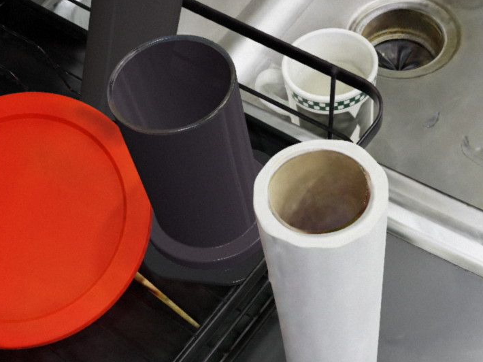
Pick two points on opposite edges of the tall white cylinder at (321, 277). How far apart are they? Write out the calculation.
True size ≈ 5.0 cm
Opposite edges: (268, 277), (382, 277)
Size in the image = 382 − 268 = 114 px
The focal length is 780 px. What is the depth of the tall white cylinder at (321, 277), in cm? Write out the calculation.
Depth = focal length × true size / size in the image = 780 × 5.0 / 114 = 34.2 cm
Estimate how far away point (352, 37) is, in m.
0.68
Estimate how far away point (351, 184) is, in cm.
32.4
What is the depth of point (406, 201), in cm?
53.0
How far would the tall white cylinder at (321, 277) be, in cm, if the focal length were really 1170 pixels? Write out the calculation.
Depth = focal length × true size / size in the image = 1170 × 5.0 / 114 = 51.3 cm
